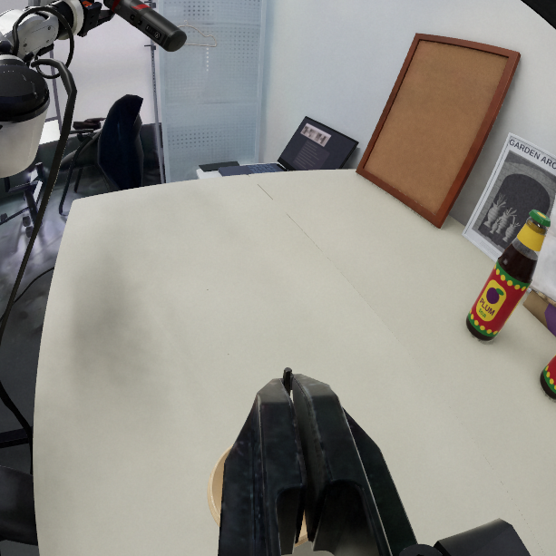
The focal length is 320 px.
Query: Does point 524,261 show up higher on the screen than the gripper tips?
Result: Yes.
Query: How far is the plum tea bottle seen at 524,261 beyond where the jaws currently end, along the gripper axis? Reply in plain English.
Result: Looks like 6.7 in.
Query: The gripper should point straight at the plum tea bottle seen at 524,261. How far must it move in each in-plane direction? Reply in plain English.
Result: Go 11.5 in to the right and 0.2 in up.
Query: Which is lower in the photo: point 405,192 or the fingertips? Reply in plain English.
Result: The fingertips are lower in the photo.
